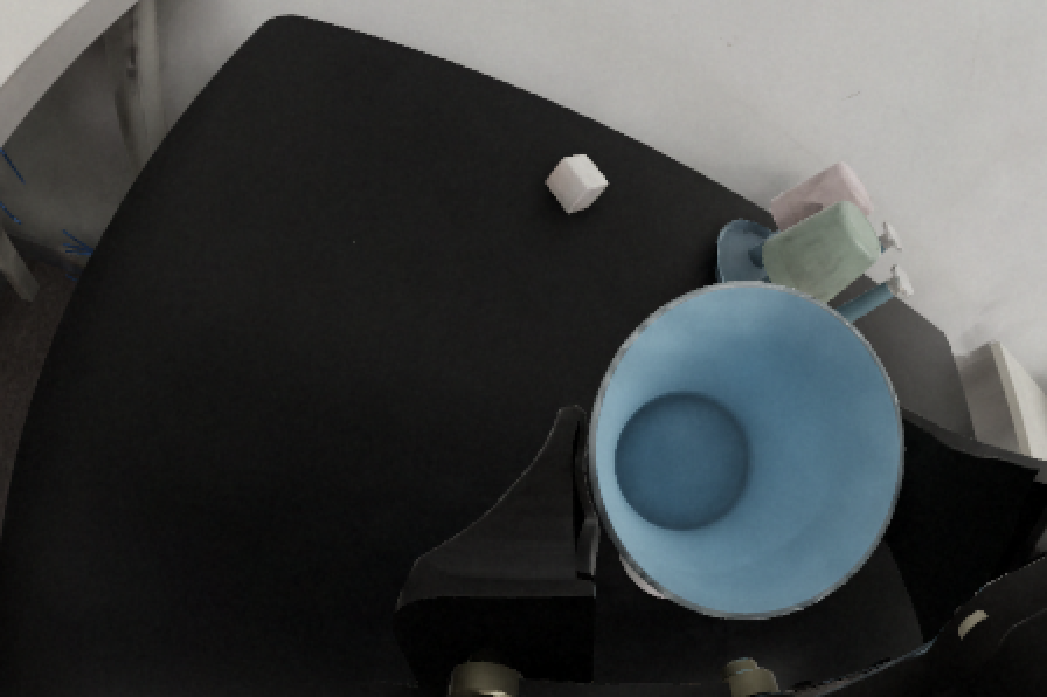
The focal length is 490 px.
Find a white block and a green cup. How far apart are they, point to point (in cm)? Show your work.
White block: pixel (578, 195), depth: about 35.4 cm
Green cup: pixel (840, 237), depth: about 32.4 cm
Gap in the image plane: about 19.9 cm
Depth gap = 35.4 - 32.4 = 3.0 cm
Straight-line distance = sqrt(gap in the image plane^2 + depth gap^2) = sqrt(19.9^2 + 3.0^2) = 20.1 cm
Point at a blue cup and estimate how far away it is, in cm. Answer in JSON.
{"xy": [777, 508], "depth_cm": 13.9}
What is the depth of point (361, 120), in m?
0.309
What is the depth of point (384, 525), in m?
0.214
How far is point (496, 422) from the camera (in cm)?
26.9
